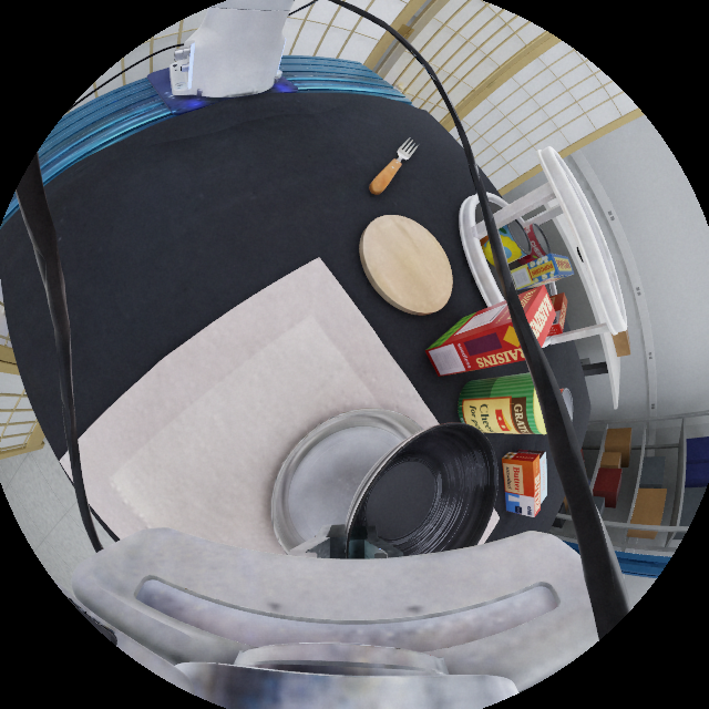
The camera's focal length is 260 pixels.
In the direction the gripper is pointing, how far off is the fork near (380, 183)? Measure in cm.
9

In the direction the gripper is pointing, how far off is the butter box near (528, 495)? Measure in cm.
15

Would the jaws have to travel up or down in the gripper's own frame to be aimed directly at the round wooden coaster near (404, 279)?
up

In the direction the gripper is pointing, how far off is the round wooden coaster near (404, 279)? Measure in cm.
10

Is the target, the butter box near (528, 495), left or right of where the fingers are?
right

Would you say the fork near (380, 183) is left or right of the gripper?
right

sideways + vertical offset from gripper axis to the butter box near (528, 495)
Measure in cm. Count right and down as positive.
25, 7

